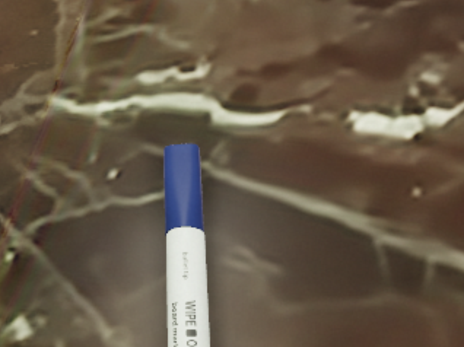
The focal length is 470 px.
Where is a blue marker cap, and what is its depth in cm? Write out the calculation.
Position in the image: (181, 194)
Endpoints: (165, 190), (201, 189)
Span in the image = √((201 − 165)² + (190 − 189)²) = 36 px
Actual span ≈ 1.5 cm
Depth = focal length × actual span / span in the image = 470 × 1.5 / 36 = 19.6 cm
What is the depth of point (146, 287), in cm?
19.4
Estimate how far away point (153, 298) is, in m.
0.19
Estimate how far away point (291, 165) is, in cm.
21.2
